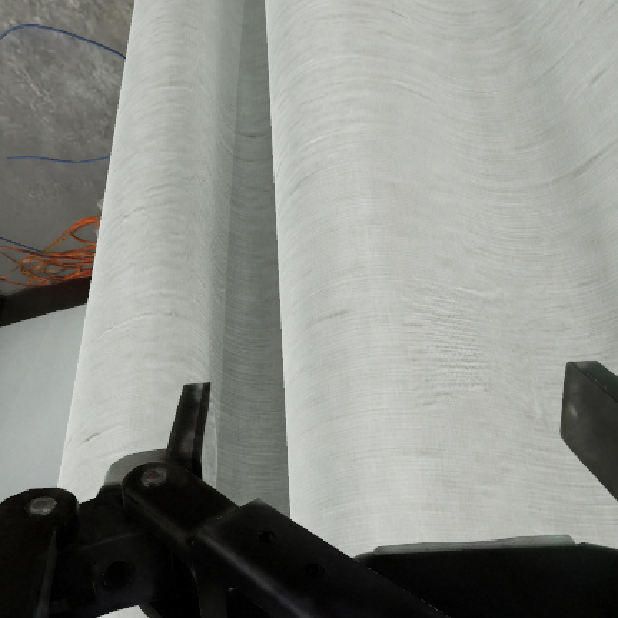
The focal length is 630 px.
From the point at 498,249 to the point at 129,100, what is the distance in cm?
32.7

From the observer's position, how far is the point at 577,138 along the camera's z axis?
35.2 cm

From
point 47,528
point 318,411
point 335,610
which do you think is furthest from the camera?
point 318,411

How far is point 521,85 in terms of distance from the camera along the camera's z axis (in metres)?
0.39

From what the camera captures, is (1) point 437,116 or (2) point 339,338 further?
(1) point 437,116

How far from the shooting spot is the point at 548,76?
38.1 cm

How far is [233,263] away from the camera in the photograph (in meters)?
0.50

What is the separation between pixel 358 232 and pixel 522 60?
18.8 cm

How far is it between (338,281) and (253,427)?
6.88 inches

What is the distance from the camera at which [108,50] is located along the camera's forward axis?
154.1 centimetres

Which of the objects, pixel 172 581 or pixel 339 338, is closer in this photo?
pixel 172 581

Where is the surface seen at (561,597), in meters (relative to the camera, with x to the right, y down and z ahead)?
(0.033, 0.038, 0.087)

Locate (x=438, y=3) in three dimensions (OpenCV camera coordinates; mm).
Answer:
(88, -208, 436)

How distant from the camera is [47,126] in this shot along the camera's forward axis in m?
1.72

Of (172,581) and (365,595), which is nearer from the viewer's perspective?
(365,595)

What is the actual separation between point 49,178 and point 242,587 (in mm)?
2020

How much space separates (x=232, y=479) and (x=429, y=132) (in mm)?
241

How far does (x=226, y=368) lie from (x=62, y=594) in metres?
0.34

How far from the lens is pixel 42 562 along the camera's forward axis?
0.293ft

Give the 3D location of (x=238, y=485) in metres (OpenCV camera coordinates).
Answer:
(-0.046, 0.112, 0.402)

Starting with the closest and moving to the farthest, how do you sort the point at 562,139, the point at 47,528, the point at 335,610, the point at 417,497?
1. the point at 335,610
2. the point at 47,528
3. the point at 417,497
4. the point at 562,139

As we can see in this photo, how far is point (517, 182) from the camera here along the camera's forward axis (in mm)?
361

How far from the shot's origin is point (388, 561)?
93mm
